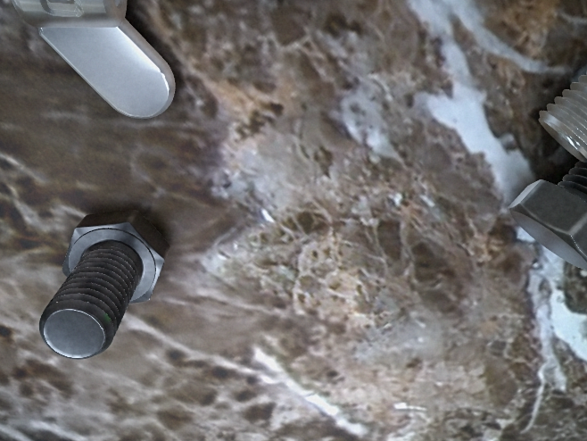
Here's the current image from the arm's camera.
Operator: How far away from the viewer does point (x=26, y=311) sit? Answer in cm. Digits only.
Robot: 12.3
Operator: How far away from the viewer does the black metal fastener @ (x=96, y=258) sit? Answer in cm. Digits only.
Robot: 9.9
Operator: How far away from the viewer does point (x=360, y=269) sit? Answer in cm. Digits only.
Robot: 12.4
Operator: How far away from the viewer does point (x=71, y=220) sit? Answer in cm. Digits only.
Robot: 11.4
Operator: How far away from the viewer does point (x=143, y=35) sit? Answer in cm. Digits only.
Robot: 9.8
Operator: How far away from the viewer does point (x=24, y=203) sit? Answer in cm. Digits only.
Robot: 11.1
